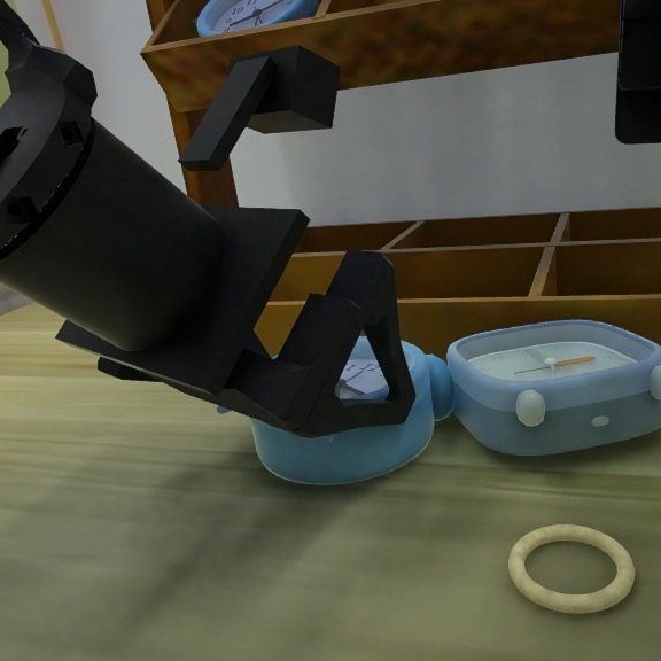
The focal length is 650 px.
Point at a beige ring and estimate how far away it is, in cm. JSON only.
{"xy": [521, 576], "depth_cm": 20.9}
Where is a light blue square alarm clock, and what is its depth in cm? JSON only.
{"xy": [567, 359], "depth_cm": 29.4}
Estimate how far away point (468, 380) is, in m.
0.288
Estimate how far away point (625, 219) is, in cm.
56.7
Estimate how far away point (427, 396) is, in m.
0.296
